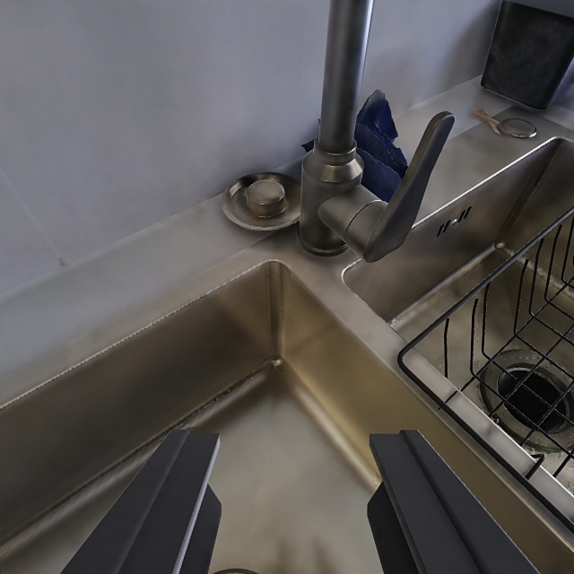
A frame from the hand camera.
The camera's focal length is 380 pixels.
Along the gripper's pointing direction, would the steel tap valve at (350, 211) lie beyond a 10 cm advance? Yes
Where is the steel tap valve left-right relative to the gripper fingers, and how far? Right 4.1 cm
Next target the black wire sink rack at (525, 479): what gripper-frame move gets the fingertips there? Right 12.9 cm, down 7.5 cm, forward 10.8 cm
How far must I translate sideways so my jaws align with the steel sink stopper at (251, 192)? Left 3.3 cm
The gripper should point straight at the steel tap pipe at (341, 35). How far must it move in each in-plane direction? Right 2.7 cm, up 16.2 cm
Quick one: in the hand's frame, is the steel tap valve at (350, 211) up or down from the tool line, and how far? Up 7.5 cm
